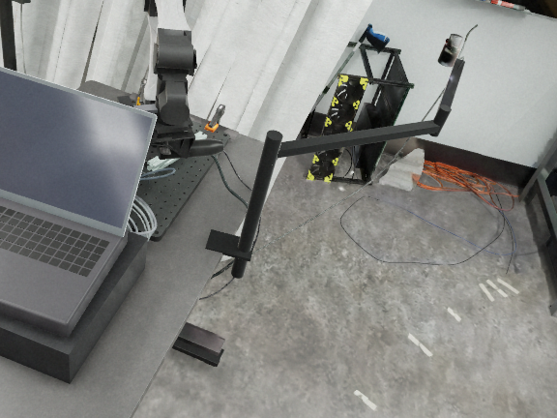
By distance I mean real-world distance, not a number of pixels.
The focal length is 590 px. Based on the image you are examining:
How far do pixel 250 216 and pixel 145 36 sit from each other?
113.7 cm

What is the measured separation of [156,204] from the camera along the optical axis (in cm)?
135.0

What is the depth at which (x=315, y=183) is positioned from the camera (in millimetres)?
3114

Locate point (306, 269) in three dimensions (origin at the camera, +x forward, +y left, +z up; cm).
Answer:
(265.7, -12.4, -27.3)

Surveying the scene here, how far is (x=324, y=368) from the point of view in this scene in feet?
7.562

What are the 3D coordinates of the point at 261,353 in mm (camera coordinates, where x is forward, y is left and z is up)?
(2286, 66, -564)

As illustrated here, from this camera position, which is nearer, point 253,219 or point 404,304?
point 253,219

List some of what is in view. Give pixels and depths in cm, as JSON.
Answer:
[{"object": "laptop", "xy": [23, 197], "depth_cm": 109.9}]

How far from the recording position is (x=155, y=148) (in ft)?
4.869

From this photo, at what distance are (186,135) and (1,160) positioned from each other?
1.206 ft

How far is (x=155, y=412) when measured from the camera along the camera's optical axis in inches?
79.40

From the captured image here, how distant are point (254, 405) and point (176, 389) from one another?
0.290 metres

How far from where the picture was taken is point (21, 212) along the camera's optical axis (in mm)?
1086

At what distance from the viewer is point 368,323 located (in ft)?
8.251

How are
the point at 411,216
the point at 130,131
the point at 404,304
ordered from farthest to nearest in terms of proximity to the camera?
the point at 411,216 > the point at 404,304 > the point at 130,131

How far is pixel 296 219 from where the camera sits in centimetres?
288.2

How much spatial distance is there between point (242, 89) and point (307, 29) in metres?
0.271

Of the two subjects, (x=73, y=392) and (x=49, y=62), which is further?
(x=49, y=62)
